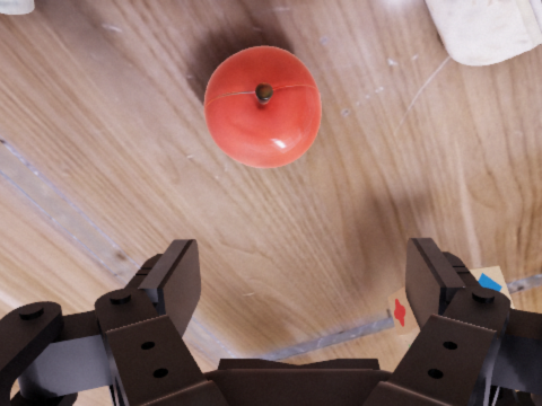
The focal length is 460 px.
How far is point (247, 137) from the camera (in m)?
0.207
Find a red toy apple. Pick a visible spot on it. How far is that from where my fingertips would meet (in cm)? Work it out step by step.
Where the fingertips would meet: pixel (302, 264), depth ≈ 15.6 cm
Red toy apple: pixel (279, 124), depth ≈ 20.7 cm
Forward = object depth - fingertip depth = 20.7 - 15.6 = 5.1 cm
Right of the fingertips ≈ -0.9 cm
Down from the fingertips ≈ -5.6 cm
Distance = √(forward² + right² + down²) = √(5.1² + (-0.9)² + (-5.6)²) = 7.6 cm
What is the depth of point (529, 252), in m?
0.369
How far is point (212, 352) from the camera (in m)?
0.428
